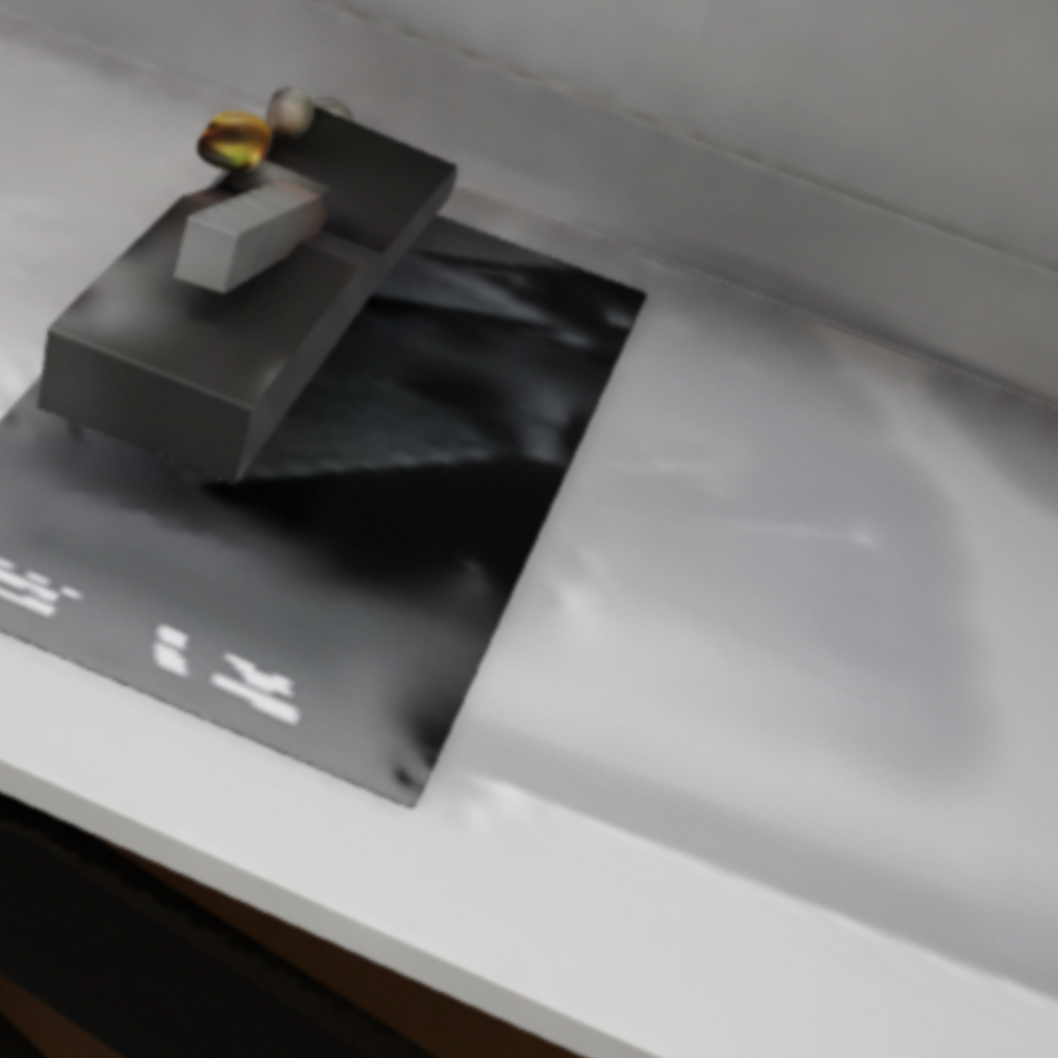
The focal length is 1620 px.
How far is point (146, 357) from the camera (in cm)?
82.0
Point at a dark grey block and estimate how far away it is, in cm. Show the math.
Position in the image: (186, 296)
Endpoints: (156, 219), (332, 349)
Apparent span = sqrt((332 - 156)^2 + (349 - 219)^2) = 219 px
Physical span ≈ 12.4 cm
Distance = focal length * physical span / apparent span = 1620 * 12.4 / 219 = 91.7 cm
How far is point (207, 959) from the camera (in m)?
0.83
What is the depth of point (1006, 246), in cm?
111.6
